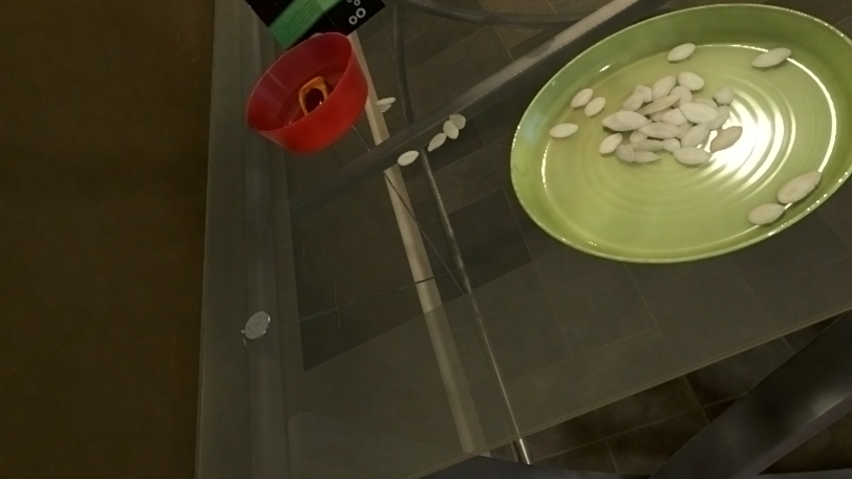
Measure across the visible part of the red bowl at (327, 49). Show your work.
Physical size ≈ 10.6 cm
Opposite edges: (269, 138), (355, 52)
Apparent size = √((355 − 269)² + (138 − 52)²) = 122 px
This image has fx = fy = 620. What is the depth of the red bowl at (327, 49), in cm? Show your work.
Distance = focal length × physical size ÷ apparent size = 620 × 10.6 ÷ 122 = 53.9 cm
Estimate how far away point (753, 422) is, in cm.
43.7
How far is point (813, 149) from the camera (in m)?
0.317
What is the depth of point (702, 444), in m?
0.479
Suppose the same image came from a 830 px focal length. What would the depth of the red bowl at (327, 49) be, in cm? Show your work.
Distance = focal length × physical size ÷ apparent size = 830 × 10.6 ÷ 122 = 72.1 cm
